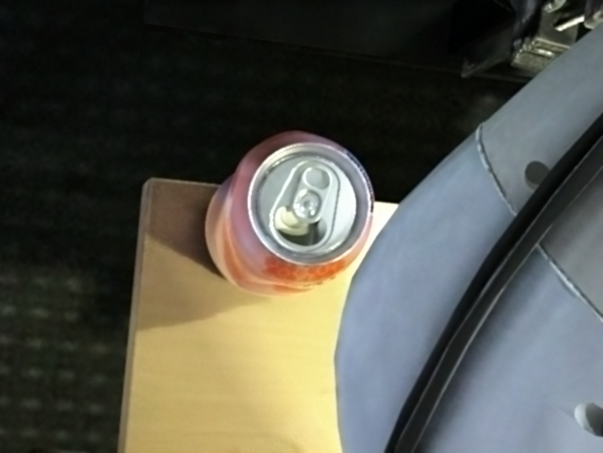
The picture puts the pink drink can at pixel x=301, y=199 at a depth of 0.88 m.
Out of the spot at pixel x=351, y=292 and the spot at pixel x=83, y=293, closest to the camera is the spot at pixel x=351, y=292.
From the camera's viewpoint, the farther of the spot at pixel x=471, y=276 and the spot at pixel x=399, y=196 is the spot at pixel x=399, y=196.
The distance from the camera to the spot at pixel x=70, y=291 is 1.75 m.
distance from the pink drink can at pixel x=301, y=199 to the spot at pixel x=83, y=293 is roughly 0.89 m
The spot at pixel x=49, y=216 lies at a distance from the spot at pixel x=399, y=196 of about 0.31 m.
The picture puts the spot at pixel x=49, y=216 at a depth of 1.75 m.
